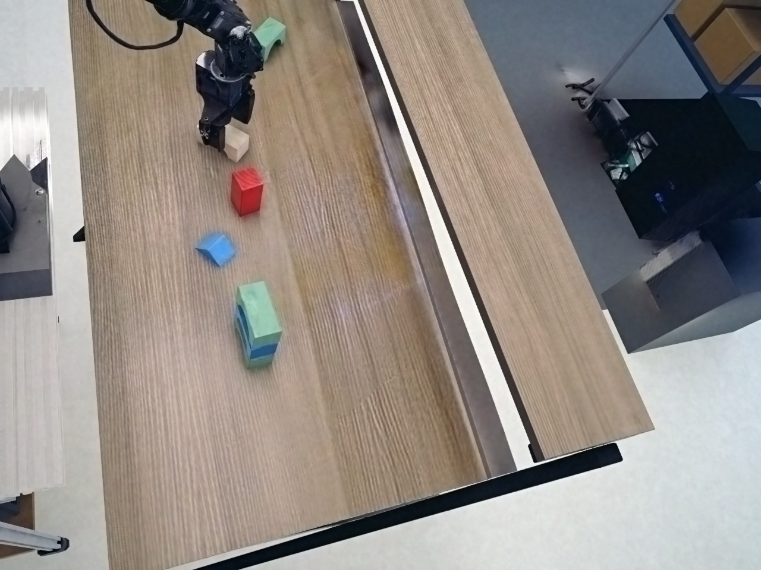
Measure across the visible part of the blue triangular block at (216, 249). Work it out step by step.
Actual span: about 3.9 cm
Opposite edges: (206, 238), (227, 260)
Span in the image = sqrt((227 - 206)^2 + (260 - 238)^2) = 30 px
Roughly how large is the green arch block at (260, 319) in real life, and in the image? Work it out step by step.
Actual span: about 6.7 cm
Opposite edges: (249, 283), (268, 344)
Span in the image = sqrt((268 - 249)^2 + (344 - 283)^2) = 64 px
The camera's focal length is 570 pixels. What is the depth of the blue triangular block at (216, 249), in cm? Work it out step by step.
Distance from the camera = focal length * actual span / span in the image = 570 * 3.9 / 30 = 74.1 cm
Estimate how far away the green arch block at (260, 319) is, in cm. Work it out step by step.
Distance from the camera = focal length * actual span / span in the image = 570 * 6.7 / 64 = 59.7 cm
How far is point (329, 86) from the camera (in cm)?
87.0
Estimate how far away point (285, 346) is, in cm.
66.6
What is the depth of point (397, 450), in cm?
64.6
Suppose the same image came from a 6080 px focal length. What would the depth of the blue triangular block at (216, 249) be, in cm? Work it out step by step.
Distance from the camera = focal length * actual span / span in the image = 6080 * 3.9 / 30 = 790.4 cm
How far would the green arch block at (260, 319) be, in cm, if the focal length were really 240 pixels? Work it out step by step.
Distance from the camera = focal length * actual span / span in the image = 240 * 6.7 / 64 = 25.1 cm
